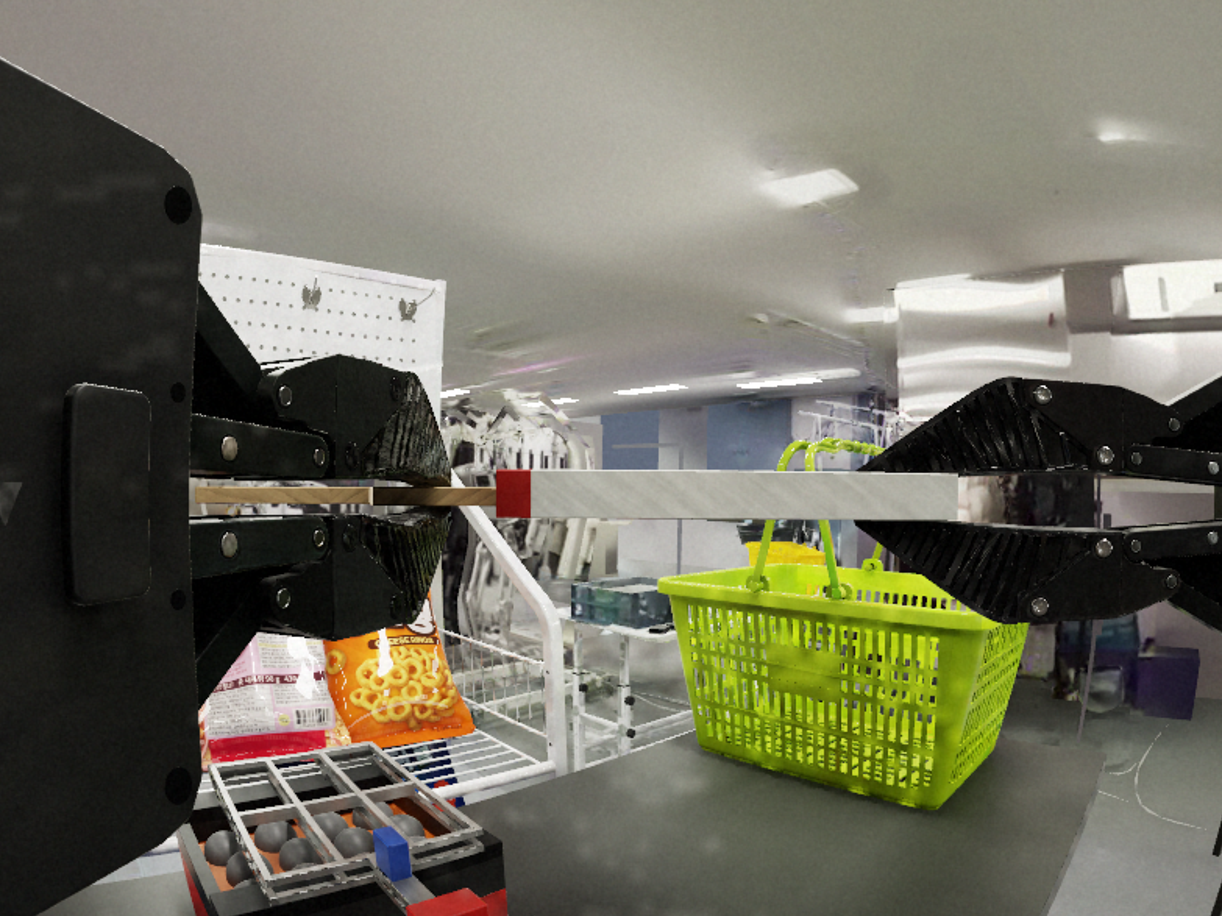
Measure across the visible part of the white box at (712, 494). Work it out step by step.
Actual size ≈ 11.8 cm
Edge pixels: (496, 494), (957, 494)
Apparent size = 957 - 496 = 461 px
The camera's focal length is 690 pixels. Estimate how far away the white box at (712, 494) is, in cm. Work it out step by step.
Depth = focal length · actual size / apparent size = 690 · 11.8 / 461 = 17.7 cm
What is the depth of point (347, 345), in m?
0.732
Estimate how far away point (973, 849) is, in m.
0.452
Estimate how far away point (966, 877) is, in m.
0.412
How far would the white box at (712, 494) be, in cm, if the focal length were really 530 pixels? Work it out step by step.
Depth = focal length · actual size / apparent size = 530 · 11.8 / 461 = 13.6 cm
